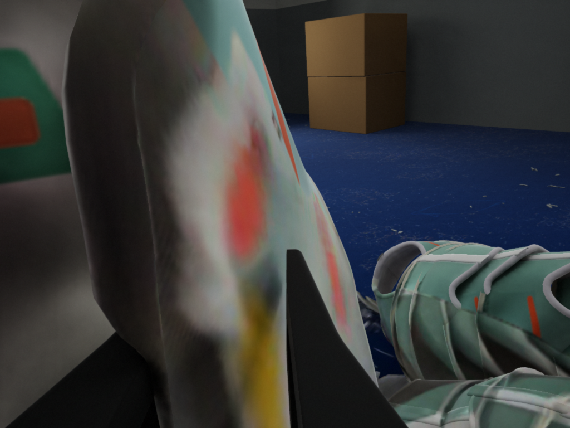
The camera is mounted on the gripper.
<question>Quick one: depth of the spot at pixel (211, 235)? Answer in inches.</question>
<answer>3.0 inches</answer>
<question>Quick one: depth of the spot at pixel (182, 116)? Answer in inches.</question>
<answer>2.7 inches</answer>
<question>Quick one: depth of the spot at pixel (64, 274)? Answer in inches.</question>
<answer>4.8 inches</answer>
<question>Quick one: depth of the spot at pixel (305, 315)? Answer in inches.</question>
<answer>3.0 inches</answer>
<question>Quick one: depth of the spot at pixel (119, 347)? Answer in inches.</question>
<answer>2.7 inches</answer>
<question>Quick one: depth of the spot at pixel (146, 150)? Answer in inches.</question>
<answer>2.3 inches</answer>
